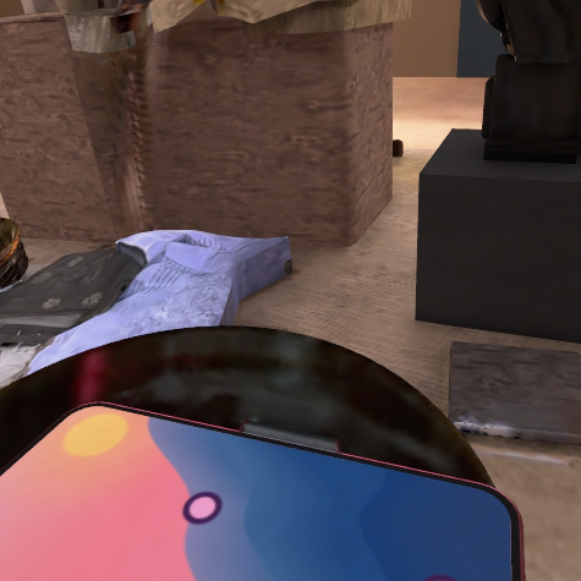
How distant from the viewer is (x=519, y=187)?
0.324m

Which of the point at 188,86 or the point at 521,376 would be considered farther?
the point at 188,86

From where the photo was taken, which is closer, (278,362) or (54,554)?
(54,554)

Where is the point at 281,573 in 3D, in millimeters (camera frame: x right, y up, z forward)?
(-2, -69, 130)

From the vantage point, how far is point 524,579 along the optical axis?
124 millimetres

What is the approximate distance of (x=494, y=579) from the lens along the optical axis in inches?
4.88

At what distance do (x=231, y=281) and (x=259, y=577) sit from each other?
1.055 feet

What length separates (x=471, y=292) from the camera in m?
0.374

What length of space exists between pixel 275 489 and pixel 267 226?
438 mm

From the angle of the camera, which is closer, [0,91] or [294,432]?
[294,432]

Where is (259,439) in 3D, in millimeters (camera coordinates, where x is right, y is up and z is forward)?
(-10, -49, 172)

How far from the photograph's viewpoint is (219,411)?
0.214 metres

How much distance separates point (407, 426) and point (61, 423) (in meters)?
0.123

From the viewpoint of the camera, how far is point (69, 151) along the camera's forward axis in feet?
1.935

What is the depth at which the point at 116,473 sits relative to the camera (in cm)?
16.3

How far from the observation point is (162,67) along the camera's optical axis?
51.7 centimetres

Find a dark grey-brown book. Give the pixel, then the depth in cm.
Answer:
[535,411], 29.1 cm
